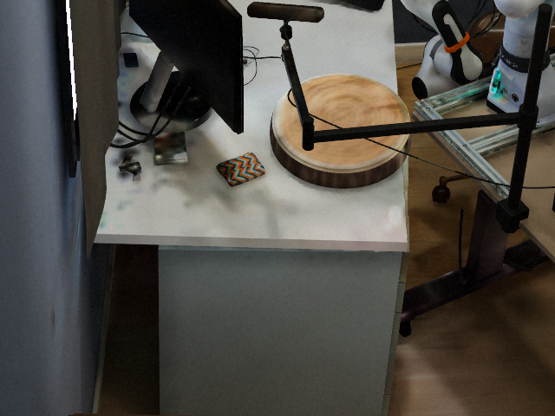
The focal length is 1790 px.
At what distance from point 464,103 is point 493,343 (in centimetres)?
78.6

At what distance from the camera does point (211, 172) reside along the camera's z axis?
4.337 metres

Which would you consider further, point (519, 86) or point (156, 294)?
point (156, 294)

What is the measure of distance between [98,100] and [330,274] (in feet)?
2.532

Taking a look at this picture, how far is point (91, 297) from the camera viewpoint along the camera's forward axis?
4.572m

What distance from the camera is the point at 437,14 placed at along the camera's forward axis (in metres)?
4.594

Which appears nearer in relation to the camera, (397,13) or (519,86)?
(519,86)

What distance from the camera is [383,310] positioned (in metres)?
4.351

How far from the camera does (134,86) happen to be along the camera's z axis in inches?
179.58

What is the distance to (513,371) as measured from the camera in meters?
4.876

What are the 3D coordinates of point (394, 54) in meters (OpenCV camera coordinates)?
(0.305, -0.403, 4.681)

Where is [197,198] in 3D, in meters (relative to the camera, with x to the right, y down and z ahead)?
(-0.191, -0.022, 4.268)

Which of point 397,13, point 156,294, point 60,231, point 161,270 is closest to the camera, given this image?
point 60,231

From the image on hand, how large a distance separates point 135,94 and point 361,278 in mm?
761

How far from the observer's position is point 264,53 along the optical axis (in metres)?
4.670

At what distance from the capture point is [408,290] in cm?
495.0

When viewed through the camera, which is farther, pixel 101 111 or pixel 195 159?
pixel 195 159

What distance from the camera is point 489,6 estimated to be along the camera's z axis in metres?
5.742

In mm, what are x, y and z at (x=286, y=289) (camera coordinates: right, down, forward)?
(22, 197, 4295)

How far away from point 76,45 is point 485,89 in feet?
4.426

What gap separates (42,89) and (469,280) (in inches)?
74.00

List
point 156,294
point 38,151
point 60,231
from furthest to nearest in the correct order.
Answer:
point 156,294 > point 60,231 > point 38,151

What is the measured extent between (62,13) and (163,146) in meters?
0.786
